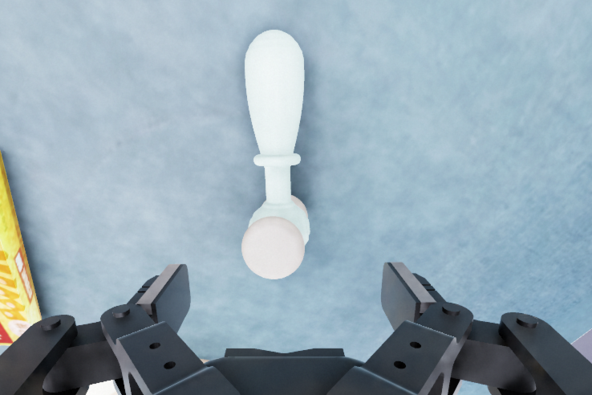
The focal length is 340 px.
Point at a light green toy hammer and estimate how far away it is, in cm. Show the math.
Location: (281, 66)
Edges: (274, 279), (279, 30)
Size in the image = √((279 − 274)² + (279 − 30)²) = 249 px
True size ≈ 12.4 cm
Depth = focal length × true size / size in the image = 340 × 12.4 / 249 = 16.9 cm
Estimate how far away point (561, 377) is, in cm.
7.5
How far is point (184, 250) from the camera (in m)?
0.26
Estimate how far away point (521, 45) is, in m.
0.20
